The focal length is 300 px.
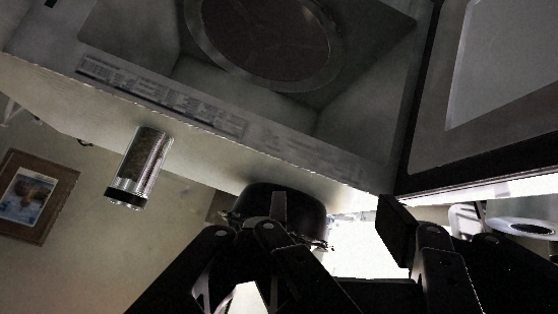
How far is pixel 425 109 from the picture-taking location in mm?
332

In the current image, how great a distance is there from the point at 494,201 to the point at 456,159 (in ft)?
0.544

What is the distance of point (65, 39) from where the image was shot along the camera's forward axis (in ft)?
0.922

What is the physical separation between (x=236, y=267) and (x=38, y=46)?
0.975ft

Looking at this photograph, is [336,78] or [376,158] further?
[336,78]

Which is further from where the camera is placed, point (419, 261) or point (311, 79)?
point (311, 79)

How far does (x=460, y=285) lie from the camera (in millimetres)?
82

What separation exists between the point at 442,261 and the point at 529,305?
0.111ft

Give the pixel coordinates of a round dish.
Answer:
(238,36)

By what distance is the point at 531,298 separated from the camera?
0.096 meters

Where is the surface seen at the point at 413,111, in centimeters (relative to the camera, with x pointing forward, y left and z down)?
(35.6, -15.8, -5.4)

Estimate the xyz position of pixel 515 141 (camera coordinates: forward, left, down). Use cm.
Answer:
(20.6, -16.0, -1.0)

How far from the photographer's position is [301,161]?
31.6 centimetres

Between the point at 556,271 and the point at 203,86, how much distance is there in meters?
0.641

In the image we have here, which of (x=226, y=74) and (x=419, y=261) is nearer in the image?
(x=419, y=261)

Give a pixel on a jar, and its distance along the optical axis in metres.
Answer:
(153,149), 0.329 metres

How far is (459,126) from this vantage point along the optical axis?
265 millimetres

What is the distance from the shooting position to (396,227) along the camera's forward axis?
138 millimetres

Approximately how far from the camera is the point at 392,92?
399mm
